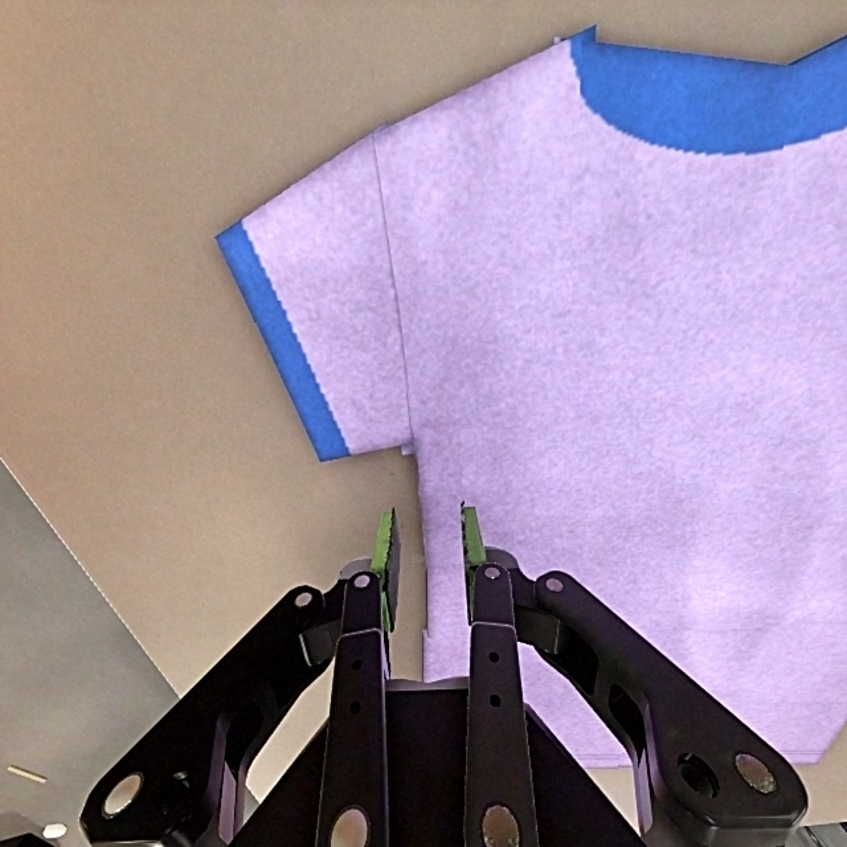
If the end effector should aim straight at point (119, 449), what in-plane move is needed?
Correction is 160 millimeters left and 30 millimeters up.
Check: point (356, 19) lies to the left of the end effector?
yep
Self-check: in my camera frame, up or down to aim at point (515, 372)?
Up, in the camera frame.
